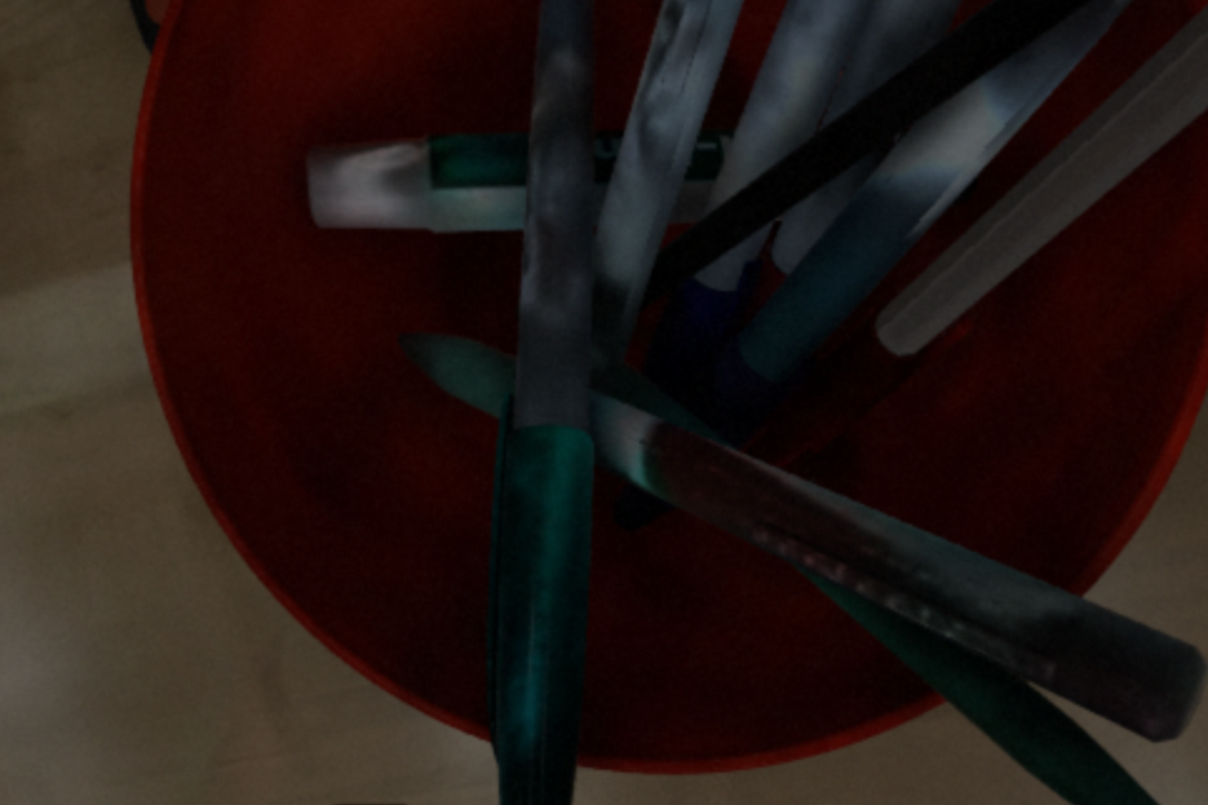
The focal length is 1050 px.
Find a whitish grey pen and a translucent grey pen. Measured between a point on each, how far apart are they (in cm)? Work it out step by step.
Whitish grey pen: pixel (695, 26), depth ≈ 13.2 cm
Translucent grey pen: pixel (1119, 688), depth ≈ 10.2 cm
Offset across the image ≈ 8.5 cm
Depth offset = 13.2 - 10.2 = 3.0 cm
Total distance = √(offset across the image² + depth offset²) = √(8.5² + 3.0²) = 9.0 cm
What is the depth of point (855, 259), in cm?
14.2
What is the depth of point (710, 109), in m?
0.203
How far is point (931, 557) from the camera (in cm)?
11.8
